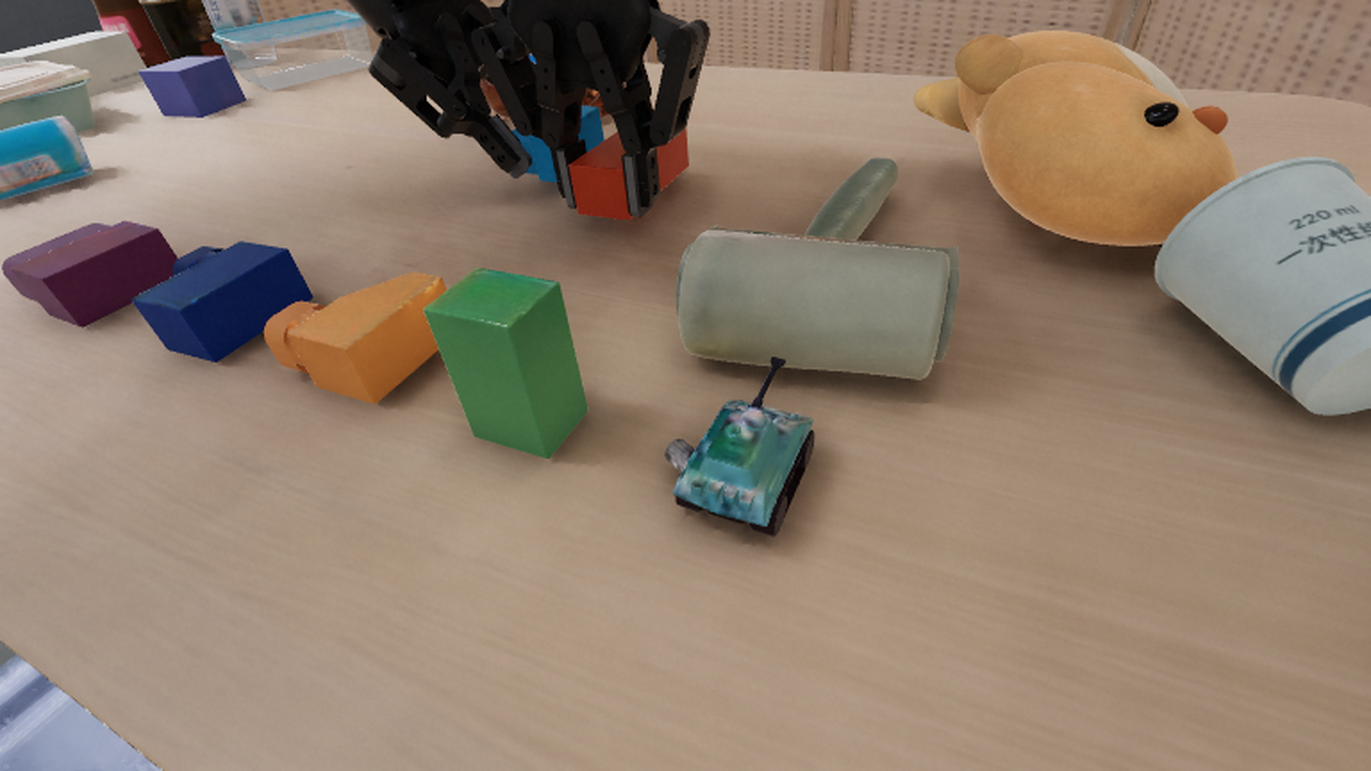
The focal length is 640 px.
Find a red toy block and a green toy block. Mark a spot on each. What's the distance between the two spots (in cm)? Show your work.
Red toy block: pixel (597, 166), depth ≈ 37.4 cm
Green toy block: pixel (518, 370), depth ≈ 22.2 cm
Gap across the image ≈ 12.3 cm
Depth gap = 37.4 - 22.2 = 15.2 cm
Total distance = √(gap across the image² + depth gap²) = √(12.3² + 15.2²) = 19.6 cm
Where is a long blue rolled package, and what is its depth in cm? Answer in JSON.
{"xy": [22, 145], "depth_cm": 51.5}
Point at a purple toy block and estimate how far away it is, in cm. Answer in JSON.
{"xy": [81, 279], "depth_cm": 35.1}
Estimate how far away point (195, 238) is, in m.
0.44
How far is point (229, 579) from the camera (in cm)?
21.9
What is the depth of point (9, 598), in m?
0.22
